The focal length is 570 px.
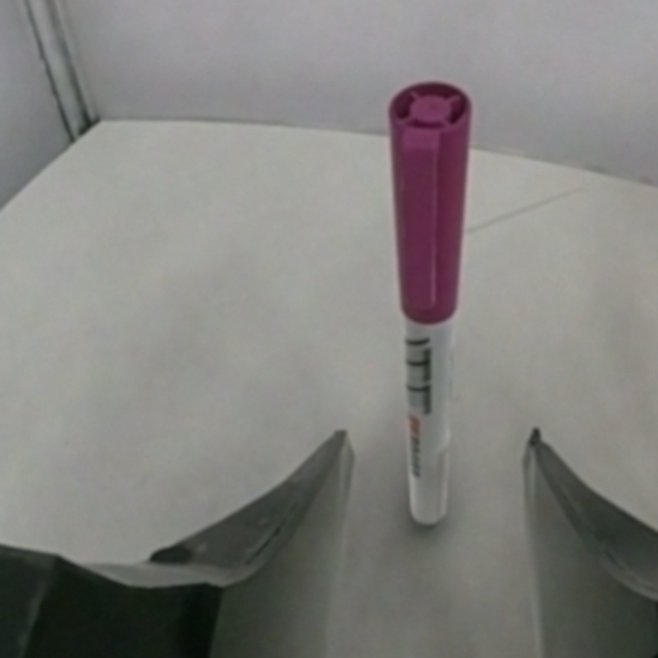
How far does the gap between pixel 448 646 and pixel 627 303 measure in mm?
168

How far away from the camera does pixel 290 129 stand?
37.0cm

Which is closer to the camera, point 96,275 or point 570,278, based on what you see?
point 570,278

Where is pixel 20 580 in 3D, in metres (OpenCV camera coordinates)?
(-0.024, 0.018, 0.036)

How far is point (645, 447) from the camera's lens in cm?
18.2

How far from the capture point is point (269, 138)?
365 mm

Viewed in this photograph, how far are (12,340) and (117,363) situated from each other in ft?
0.246

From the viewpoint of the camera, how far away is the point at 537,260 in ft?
0.838

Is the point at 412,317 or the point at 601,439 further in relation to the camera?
the point at 601,439

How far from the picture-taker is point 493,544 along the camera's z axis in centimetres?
16.9

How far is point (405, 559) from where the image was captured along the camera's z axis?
0.170 m

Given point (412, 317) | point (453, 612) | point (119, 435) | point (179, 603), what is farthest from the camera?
point (119, 435)

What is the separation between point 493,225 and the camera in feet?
0.906

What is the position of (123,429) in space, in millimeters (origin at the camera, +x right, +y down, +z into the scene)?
(-85, 39, 222)

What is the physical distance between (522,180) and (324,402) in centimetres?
17.8

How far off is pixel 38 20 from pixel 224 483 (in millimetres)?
417

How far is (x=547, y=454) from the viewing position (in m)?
0.118
